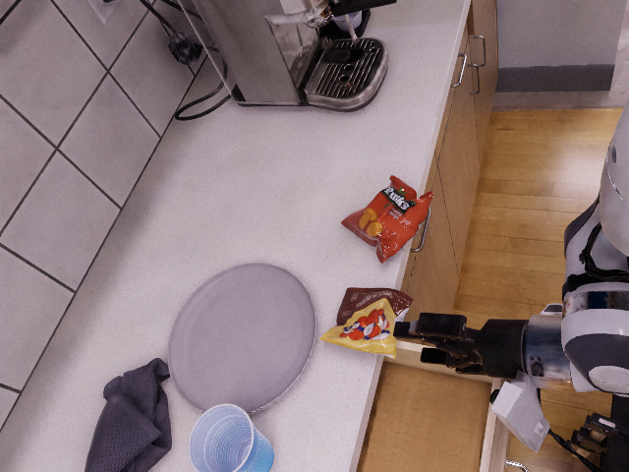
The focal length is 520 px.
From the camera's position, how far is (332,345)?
810 mm

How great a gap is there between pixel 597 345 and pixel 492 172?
1519 mm

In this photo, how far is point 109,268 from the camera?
1.05 m

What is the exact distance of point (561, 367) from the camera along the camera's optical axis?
0.58 m

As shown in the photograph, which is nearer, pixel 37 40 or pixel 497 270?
pixel 37 40

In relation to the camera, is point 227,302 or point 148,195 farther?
point 148,195

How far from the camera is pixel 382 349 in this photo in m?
0.74

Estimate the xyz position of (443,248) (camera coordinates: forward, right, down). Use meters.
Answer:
(1.344, 0.334, 0.032)

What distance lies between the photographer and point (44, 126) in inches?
36.88

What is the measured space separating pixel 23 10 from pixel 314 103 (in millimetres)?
542

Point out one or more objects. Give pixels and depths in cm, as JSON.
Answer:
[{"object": "snack bag", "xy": [359, 306], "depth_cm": 80.2}, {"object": "dark grey cloth", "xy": [126, 434], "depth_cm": 78.0}, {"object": "drip tray grid", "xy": [367, 73], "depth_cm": 104.9}, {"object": "grey plate", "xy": [257, 339], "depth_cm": 85.0}, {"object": "low cabinet door", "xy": [462, 136], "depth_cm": 143.0}, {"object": "red chip bag", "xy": [393, 226], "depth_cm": 83.6}]

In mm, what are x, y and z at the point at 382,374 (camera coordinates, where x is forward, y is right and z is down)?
(919, 121, 244)

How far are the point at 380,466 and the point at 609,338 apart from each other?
0.49 meters

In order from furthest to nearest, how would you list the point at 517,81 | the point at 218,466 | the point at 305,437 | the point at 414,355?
the point at 517,81, the point at 414,355, the point at 305,437, the point at 218,466

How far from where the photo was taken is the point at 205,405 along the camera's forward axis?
0.81 m

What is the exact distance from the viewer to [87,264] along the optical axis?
1.06m

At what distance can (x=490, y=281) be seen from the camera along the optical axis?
169.0 cm
